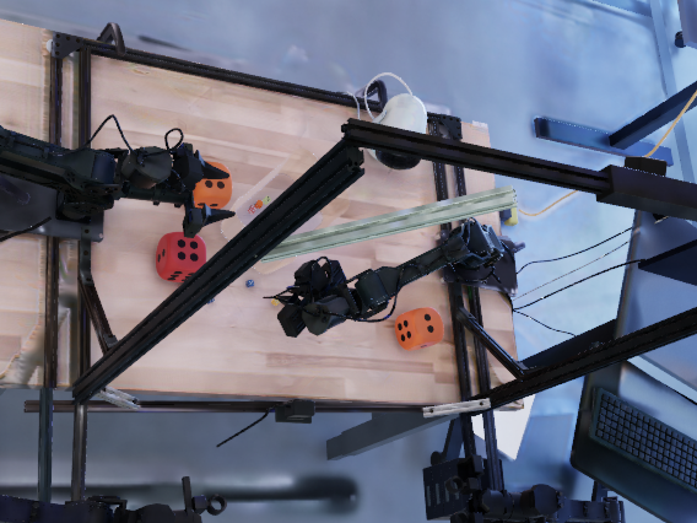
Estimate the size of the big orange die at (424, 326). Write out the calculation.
True span ≈ 11.0 cm
Edges: (396, 336), (442, 320)
Apparent span = sqrt((442 - 396)^2 + (336 - 320)^2) = 49 px
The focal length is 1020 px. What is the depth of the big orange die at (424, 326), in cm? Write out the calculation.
Distance from the camera = focal length * true span / apparent span = 1020 * 11.0 / 49 = 229.0 cm
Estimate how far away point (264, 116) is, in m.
2.283
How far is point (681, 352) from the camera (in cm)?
252.7
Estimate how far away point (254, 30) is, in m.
3.425
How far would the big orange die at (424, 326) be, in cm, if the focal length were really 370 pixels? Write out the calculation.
Distance from the camera = focal length * true span / apparent span = 370 * 11.0 / 49 = 83.1 cm
